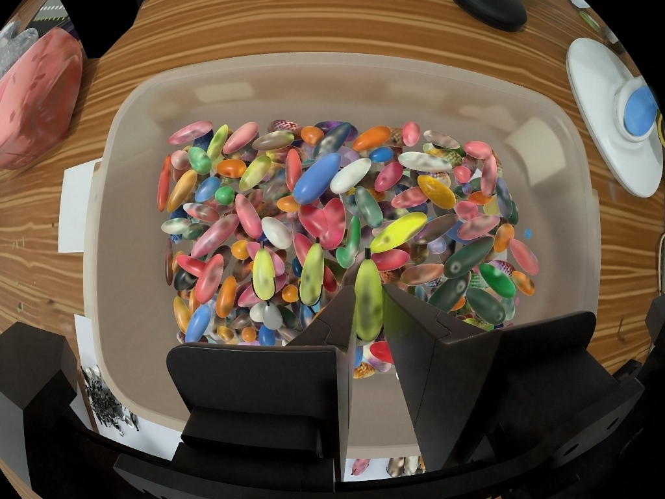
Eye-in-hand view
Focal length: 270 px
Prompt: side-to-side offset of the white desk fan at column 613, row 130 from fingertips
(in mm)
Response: right by 329 mm

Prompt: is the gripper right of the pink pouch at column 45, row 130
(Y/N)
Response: Y

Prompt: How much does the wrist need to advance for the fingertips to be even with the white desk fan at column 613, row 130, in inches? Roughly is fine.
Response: 5 in

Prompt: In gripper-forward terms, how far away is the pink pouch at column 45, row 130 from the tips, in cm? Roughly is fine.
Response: 12 cm

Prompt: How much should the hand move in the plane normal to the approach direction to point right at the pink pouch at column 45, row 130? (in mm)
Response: left by 367 mm, up by 134 mm

